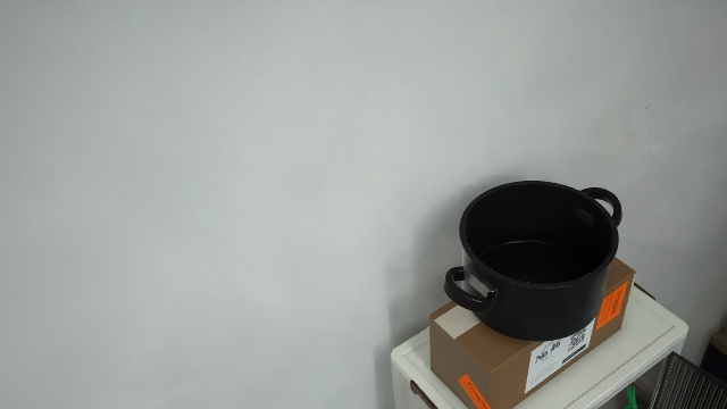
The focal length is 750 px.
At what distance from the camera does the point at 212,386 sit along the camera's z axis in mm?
1255

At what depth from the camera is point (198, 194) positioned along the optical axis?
3.352 feet

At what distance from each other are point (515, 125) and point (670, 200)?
64.7cm

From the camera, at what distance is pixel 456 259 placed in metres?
1.421

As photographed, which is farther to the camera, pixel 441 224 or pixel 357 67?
pixel 441 224

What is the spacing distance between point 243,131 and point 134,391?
463 millimetres

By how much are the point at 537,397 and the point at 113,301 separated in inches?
28.13

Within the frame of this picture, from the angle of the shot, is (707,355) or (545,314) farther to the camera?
(707,355)

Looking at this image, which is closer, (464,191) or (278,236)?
(278,236)

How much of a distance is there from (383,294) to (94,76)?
68.6 centimetres

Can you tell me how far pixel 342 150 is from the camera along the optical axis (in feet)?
3.662

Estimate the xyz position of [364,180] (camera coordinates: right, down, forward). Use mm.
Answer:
(1, -38, 1174)

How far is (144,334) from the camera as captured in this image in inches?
43.71

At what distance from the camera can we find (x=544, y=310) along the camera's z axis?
1.119 metres

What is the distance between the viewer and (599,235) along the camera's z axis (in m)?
1.216

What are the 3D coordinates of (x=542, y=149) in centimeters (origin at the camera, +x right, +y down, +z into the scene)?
(32.8, -10.1, 137.4)

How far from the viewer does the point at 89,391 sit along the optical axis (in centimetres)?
111.4
